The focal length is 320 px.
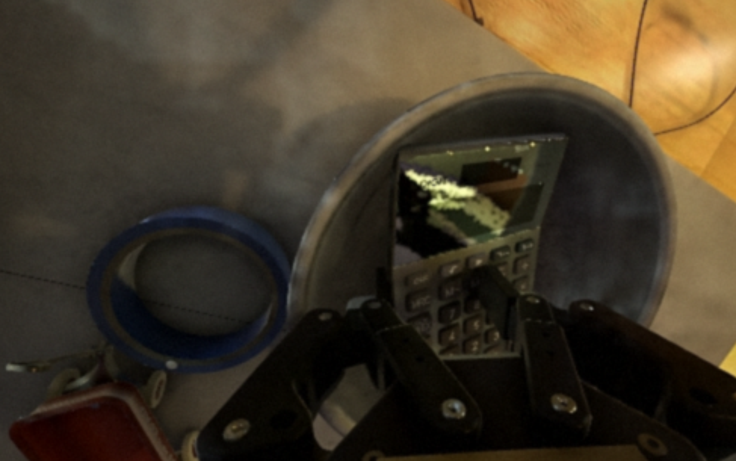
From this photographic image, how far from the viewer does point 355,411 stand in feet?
0.512

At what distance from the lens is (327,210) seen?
0.116m

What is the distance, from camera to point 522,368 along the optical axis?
87 mm

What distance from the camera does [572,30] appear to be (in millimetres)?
940

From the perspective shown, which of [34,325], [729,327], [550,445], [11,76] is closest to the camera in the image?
[550,445]

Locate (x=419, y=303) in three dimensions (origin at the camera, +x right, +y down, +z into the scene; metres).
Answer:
(0.026, 0.035, 0.149)

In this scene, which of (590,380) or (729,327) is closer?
(590,380)

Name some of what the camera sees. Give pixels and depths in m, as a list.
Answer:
- red toy wagon [74, 451]: 0.194 m

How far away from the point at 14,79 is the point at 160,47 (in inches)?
2.46

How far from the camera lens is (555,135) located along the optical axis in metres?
0.148

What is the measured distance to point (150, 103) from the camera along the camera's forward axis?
175mm

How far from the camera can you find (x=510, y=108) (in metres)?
0.139

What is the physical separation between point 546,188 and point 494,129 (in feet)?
0.137

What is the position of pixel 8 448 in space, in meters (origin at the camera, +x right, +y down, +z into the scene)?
(-0.217, 0.134, 0.216)

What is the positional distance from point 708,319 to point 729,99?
4.667 feet

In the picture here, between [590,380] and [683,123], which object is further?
[683,123]

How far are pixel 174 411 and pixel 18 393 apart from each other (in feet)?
0.263

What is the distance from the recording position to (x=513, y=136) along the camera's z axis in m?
0.139
